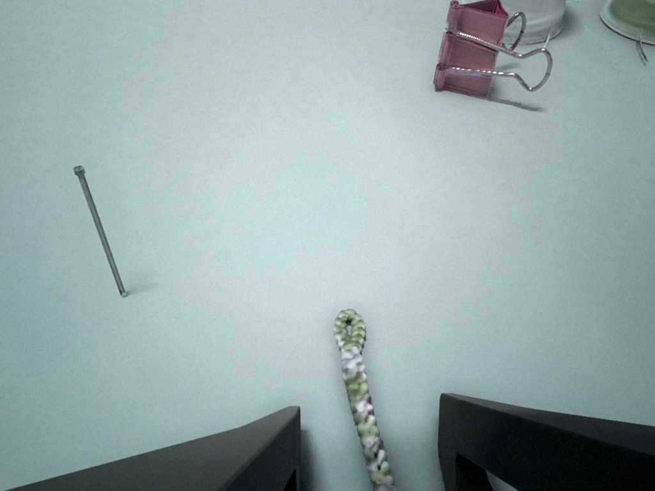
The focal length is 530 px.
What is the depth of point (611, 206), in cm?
16.7
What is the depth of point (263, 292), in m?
0.14
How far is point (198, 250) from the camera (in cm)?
15.6
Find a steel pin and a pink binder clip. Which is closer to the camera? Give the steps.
Steel pin: pixel (84, 186), depth ≈ 11.9 cm
Pink binder clip: pixel (473, 66), depth ≈ 20.2 cm
Compare the depths: 11.9 < 20.2
Answer: steel pin
